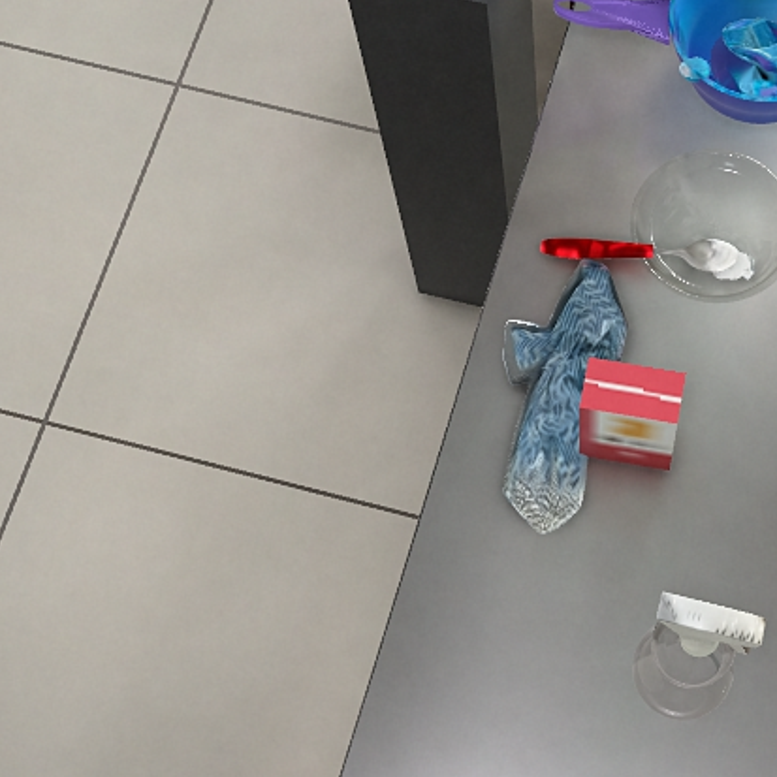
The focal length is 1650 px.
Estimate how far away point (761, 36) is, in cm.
148.6
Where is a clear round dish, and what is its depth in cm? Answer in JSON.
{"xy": [704, 185], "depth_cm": 145.8}
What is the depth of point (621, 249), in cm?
141.8
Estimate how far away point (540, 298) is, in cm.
142.1
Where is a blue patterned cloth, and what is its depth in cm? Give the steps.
Position in the image: (546, 480)
Edges: (527, 522), (580, 261)
Span in pixels = √((580 - 527)² + (522 - 261)²) = 266 px
Real span ≈ 23.3 cm
Distance from the camera = focal length × real span / span in pixels = 1650 × 23.3 / 266 = 144.5 cm
